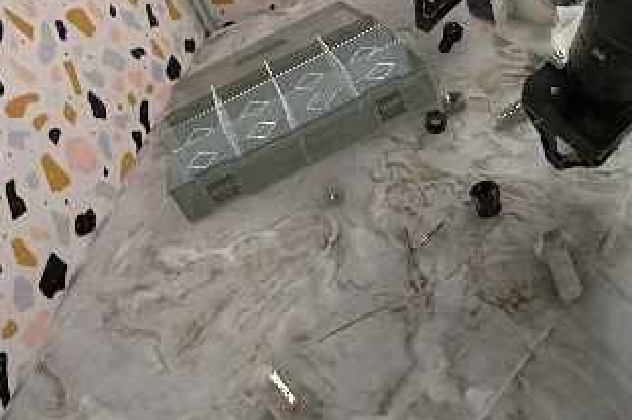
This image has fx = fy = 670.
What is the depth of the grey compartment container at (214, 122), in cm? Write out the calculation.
Physical size ≈ 31.0 cm
Edges: (163, 164), (415, 38)
Size in pixels = √((415 - 163)² + (164 - 38)²) = 282 px
Distance = focal length × physical size / size in pixels = 670 × 31.0 / 282 = 73.7 cm
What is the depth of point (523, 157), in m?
0.557
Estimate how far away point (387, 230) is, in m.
0.553
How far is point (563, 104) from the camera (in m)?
0.371
